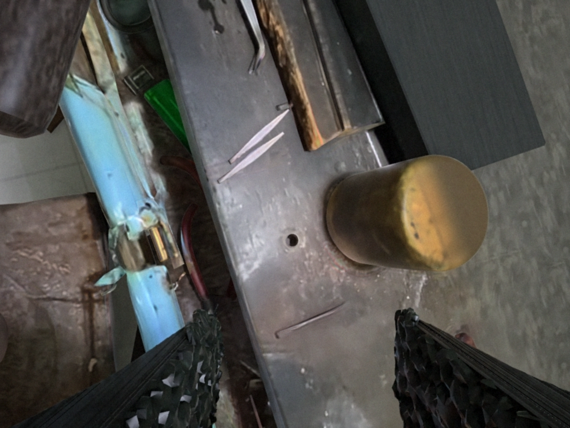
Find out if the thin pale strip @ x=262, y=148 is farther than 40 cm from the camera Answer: No.
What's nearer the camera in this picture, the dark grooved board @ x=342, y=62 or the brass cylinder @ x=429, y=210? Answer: The brass cylinder.
